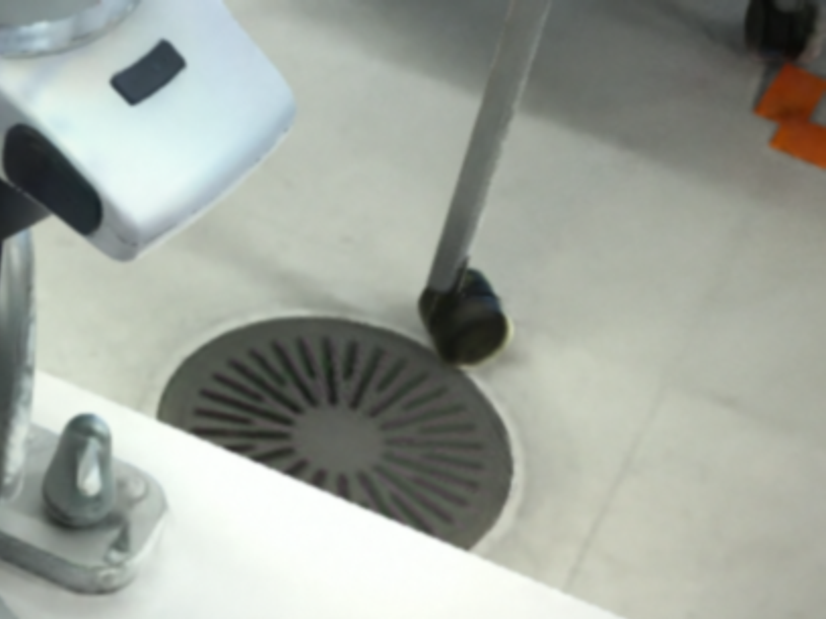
How far from the camera would you say the toy tap knob located at (88, 443) is? Approx. 97.4 cm
Set the gripper width for the toy tap knob located at (88, 443): how wide is it? Approx. 2.5 cm
